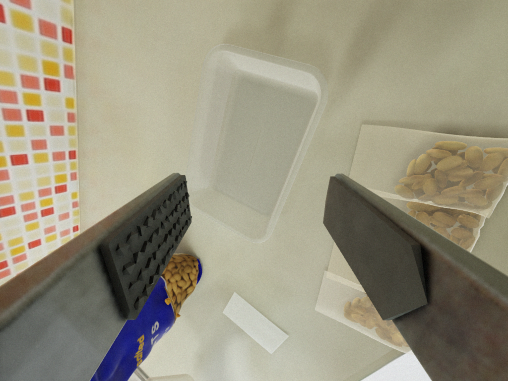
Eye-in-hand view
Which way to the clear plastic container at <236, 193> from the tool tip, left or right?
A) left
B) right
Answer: A
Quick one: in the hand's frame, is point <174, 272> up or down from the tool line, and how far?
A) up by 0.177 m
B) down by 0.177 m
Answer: B
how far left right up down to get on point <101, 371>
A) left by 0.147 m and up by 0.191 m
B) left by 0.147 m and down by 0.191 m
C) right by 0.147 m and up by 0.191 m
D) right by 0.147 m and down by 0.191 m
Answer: B
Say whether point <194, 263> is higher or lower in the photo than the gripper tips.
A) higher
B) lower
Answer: B
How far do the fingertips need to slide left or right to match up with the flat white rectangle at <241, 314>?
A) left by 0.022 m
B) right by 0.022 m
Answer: A
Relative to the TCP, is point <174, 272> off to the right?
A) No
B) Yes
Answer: A
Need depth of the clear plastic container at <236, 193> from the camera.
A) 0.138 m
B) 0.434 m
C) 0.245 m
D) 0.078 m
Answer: C
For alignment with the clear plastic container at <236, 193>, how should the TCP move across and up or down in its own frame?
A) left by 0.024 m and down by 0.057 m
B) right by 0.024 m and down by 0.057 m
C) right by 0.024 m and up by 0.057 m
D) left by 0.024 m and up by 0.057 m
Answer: A
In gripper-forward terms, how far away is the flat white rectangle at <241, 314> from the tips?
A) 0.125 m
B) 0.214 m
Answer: A
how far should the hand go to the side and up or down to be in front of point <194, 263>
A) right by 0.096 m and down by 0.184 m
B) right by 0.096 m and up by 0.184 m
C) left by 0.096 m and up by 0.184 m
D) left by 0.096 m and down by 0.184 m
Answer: D
